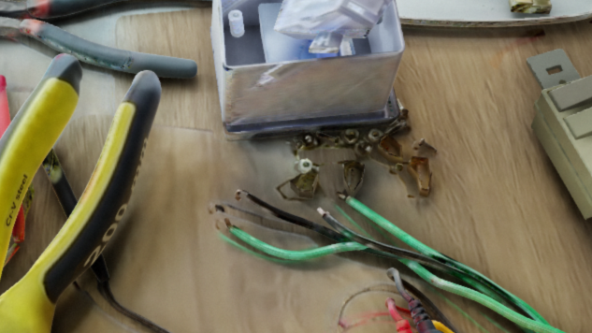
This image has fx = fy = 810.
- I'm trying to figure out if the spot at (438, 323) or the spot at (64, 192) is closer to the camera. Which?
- the spot at (438, 323)
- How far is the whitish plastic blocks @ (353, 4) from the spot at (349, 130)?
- 0.071m
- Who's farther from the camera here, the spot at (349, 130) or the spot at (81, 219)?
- the spot at (349, 130)
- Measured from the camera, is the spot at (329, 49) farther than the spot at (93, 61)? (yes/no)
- no
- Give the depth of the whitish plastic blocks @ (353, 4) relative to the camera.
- 0.343m
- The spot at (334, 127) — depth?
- 0.392m
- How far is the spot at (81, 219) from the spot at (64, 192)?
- 0.039m
